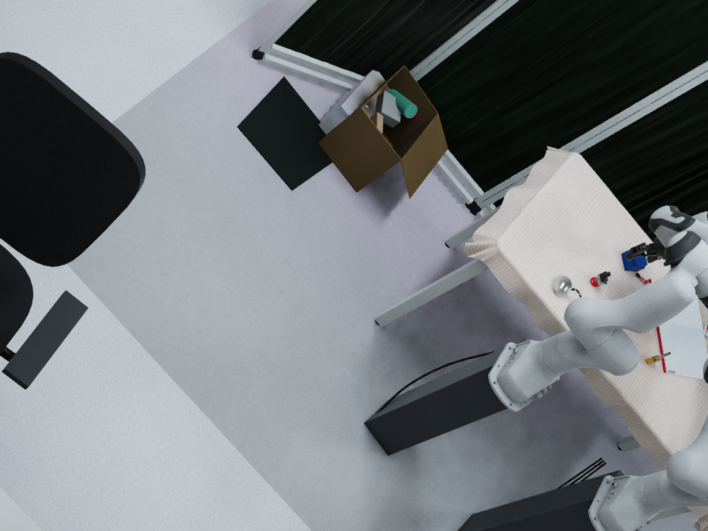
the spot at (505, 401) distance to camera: 11.8 ft
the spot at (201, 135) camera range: 14.1 ft
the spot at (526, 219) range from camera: 12.9 ft
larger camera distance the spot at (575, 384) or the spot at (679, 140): The spot at (575, 384)
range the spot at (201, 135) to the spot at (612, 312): 5.4 ft
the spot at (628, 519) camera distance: 11.9 ft
